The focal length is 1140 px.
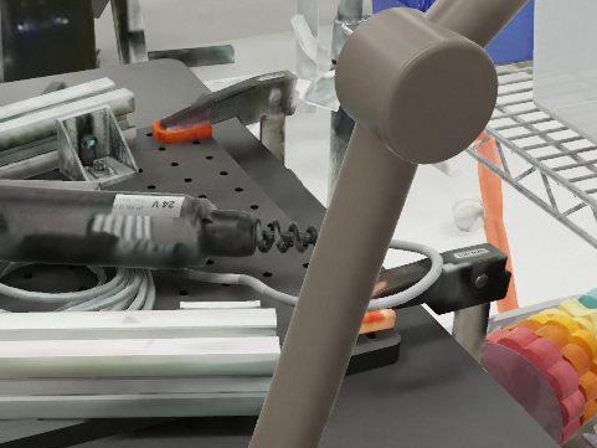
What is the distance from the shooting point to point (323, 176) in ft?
8.122

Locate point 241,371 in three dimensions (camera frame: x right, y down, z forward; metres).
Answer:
(-0.026, 0.068, 0.523)

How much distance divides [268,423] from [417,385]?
0.257 metres

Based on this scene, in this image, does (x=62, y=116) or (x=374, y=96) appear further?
(x=62, y=116)

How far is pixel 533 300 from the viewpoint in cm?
206.5

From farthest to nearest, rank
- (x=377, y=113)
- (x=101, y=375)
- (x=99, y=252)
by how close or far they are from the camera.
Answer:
(x=99, y=252)
(x=101, y=375)
(x=377, y=113)

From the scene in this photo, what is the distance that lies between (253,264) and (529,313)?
93.4cm

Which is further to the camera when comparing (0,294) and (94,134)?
(94,134)

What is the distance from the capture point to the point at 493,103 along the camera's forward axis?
30.7 centimetres

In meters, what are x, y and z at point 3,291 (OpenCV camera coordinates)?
(-0.157, 0.035, 0.594)

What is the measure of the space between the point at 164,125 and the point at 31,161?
4.10 inches

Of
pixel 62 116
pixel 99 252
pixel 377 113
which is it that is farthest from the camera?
pixel 62 116

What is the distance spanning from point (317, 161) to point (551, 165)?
503mm

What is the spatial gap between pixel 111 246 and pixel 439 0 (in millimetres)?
336

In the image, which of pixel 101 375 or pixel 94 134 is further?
pixel 94 134

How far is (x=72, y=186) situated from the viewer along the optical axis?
639mm

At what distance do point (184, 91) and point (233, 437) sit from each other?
42.7 cm

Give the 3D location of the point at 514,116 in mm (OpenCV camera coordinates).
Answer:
(179, -89, 985)

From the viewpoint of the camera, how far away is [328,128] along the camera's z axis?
2695 mm

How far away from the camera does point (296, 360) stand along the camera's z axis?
33.1 cm

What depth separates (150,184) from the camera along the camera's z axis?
29.25 inches

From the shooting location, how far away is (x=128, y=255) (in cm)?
60.9

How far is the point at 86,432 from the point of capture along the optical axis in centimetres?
53.2
